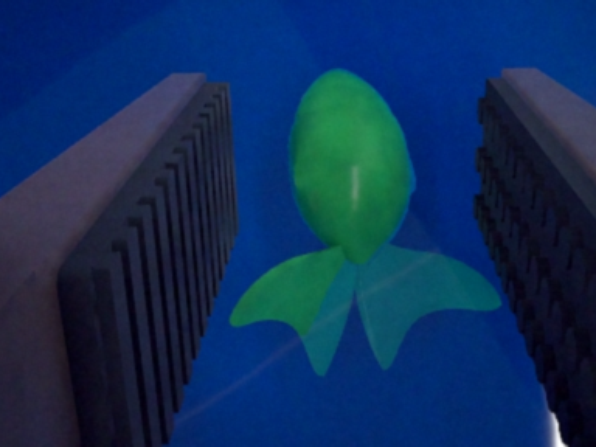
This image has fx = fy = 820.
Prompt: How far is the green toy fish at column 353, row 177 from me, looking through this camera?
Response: 10.0 cm.

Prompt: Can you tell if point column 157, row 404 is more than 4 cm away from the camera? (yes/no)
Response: Yes.

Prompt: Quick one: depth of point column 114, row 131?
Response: 7.5 cm.

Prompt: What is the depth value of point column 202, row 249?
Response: 8.0 cm.

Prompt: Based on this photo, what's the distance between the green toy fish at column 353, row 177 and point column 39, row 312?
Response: 5.8 cm.

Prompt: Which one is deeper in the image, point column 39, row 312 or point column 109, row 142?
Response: Point column 109, row 142.

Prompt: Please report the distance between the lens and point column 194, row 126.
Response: 8.0 cm.

